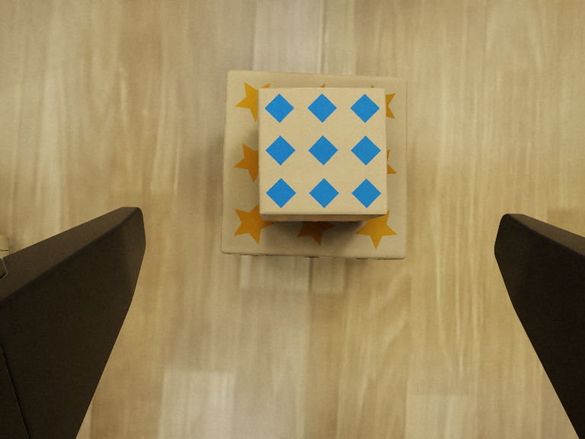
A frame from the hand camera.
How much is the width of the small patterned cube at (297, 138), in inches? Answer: 1.2 in
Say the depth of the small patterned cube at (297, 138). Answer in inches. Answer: 4.5 in
